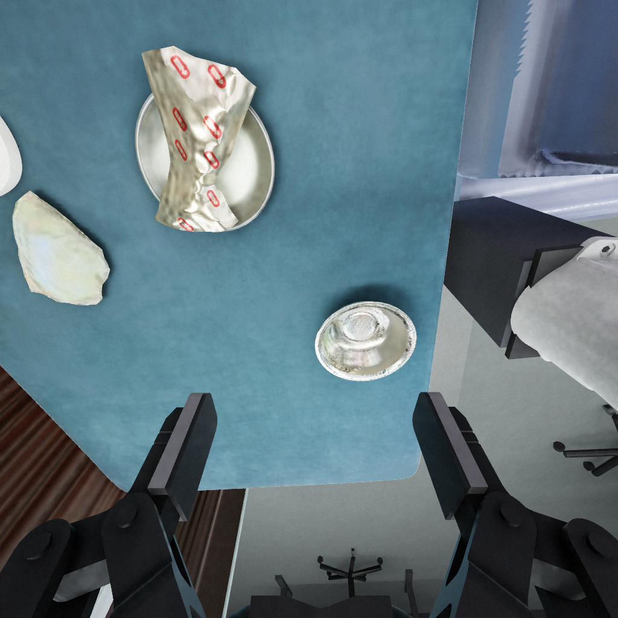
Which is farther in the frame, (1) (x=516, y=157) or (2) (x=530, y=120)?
(1) (x=516, y=157)

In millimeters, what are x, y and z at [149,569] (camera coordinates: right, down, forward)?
(-37, 60, 65)

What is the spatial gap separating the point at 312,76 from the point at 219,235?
0.18 metres

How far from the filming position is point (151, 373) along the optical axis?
0.45 metres

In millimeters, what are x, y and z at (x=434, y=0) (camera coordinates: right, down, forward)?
(103, -252, 228)

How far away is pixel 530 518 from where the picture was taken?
7.3 cm

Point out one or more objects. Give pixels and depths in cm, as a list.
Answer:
- beige crumpled packet [69,272]: 32.2 cm
- silver metal bowl [380,334]: 40.3 cm

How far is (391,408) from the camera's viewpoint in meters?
0.49

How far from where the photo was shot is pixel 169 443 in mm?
92

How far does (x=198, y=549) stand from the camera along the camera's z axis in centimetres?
94.7

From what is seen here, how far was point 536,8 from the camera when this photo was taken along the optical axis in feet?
1.14

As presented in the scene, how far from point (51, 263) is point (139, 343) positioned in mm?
150

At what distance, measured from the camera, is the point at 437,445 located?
0.322 ft

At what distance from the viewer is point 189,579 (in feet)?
0.26

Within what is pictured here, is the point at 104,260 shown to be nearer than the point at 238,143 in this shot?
No

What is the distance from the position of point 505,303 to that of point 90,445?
788 millimetres

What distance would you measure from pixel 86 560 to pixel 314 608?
0.189ft
